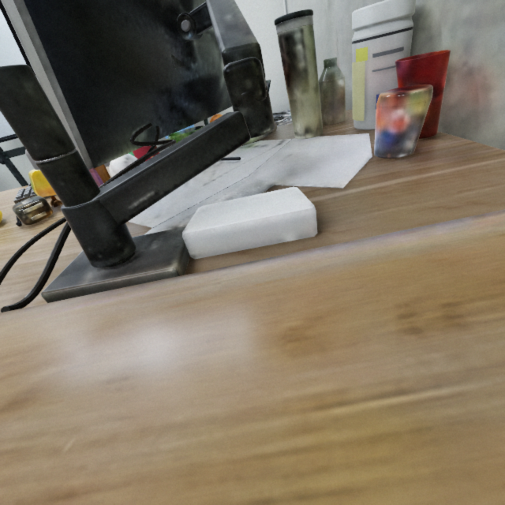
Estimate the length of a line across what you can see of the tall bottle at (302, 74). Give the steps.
Actual size: about 7.2 cm
Endpoints: (284, 76), (317, 73)
Apparent size = sqrt((317 - 284)^2 + (76 - 73)^2) = 33 px
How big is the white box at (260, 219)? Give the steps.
Actual size: about 14.7 cm
Endpoints: (182, 234), (315, 209)
Apparent size = sqrt((315 - 182)^2 + (234 - 209)^2) = 135 px
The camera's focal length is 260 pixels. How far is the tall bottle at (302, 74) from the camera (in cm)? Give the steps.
Depth = focal length * actual size / apparent size = 260 * 7.2 / 33 = 56.7 cm
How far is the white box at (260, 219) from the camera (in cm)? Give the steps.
Depth = focal length * actual size / apparent size = 260 * 14.7 / 135 = 28.3 cm
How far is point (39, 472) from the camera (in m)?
0.12
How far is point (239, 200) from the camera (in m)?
0.33
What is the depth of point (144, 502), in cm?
10.3
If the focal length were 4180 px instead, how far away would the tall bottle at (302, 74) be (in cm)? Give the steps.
Depth = focal length * actual size / apparent size = 4180 * 7.2 / 33 = 912.0 cm
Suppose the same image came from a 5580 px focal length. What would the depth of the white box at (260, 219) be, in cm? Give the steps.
Depth = focal length * actual size / apparent size = 5580 * 14.7 / 135 = 607.6 cm
